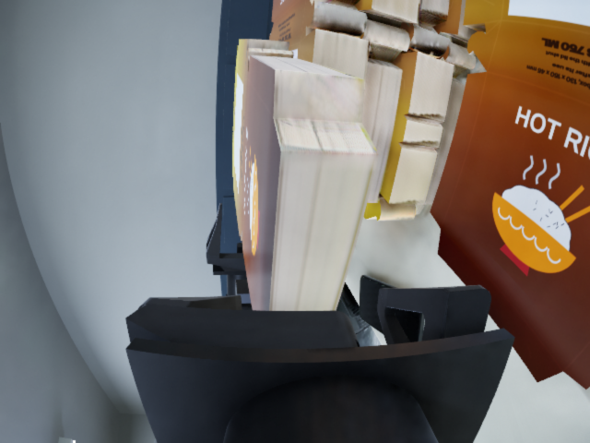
Q: What distance separates the spot at pixel column 515, row 347 from the camera? Tell me briefly.
A: Close to 16.4 centimetres.
Q: What distance separates the spot at pixel column 534, row 257 from the camera? Tell me briefly.
A: Close to 15.8 centimetres.
Q: What distance separates the spot at pixel column 584, row 152 from the camera? Tell me briefly.
A: Close to 11.6 centimetres.
Q: What distance separates the spot at pixel column 406, row 351 from the camera? Tell me briefly.
A: Close to 6.5 centimetres.
Q: What distance separates the spot at pixel column 442, row 51 from the camera? Tell me briefly.
A: Close to 22.6 centimetres.
